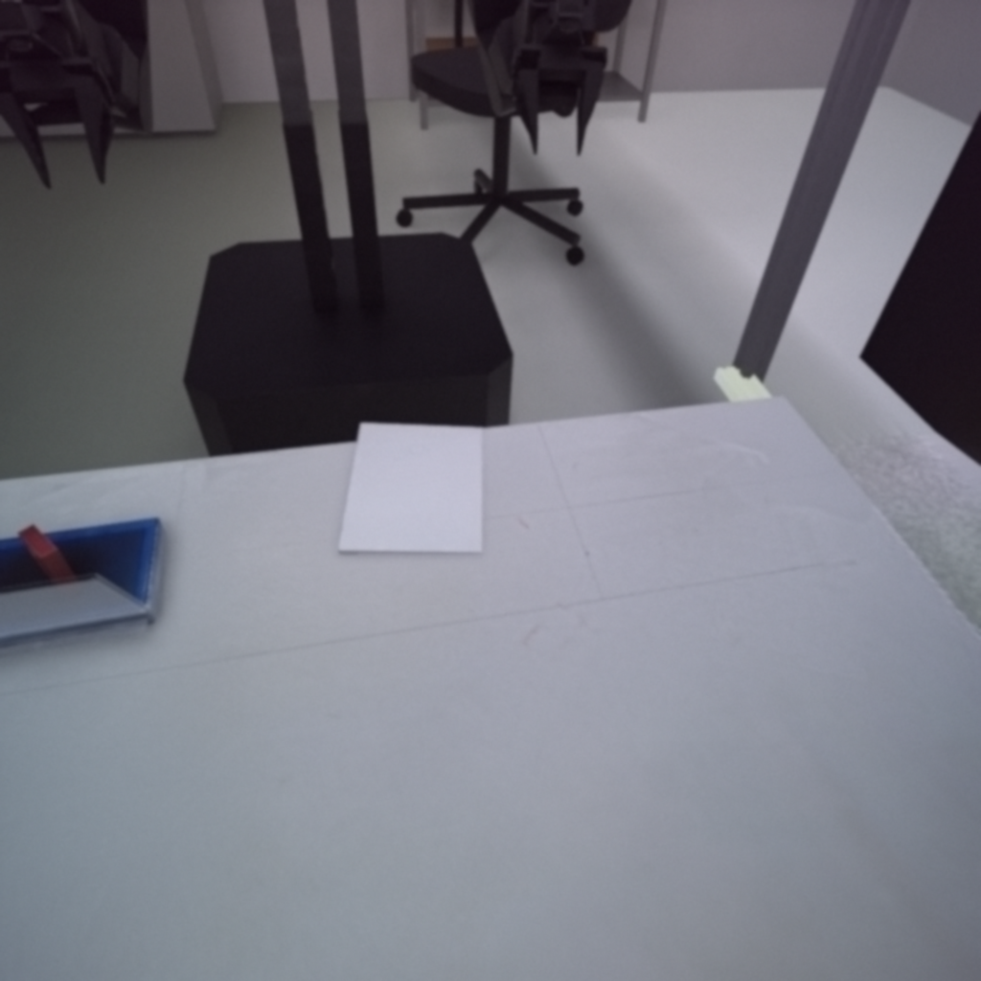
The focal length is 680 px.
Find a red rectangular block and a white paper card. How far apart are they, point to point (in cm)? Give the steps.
Red rectangular block: pixel (57, 563), depth ≈ 42.4 cm
White paper card: pixel (424, 496), depth ≈ 54.2 cm
Difference across the image ≈ 22.2 cm
Depth difference = 54.2 - 42.4 = 11.8 cm
Distance = √(difference across the image² + depth difference²) = √(22.2² + 11.8²) = 25.1 cm
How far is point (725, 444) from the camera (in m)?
0.604
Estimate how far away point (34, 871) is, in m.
0.347
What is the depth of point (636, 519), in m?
0.535
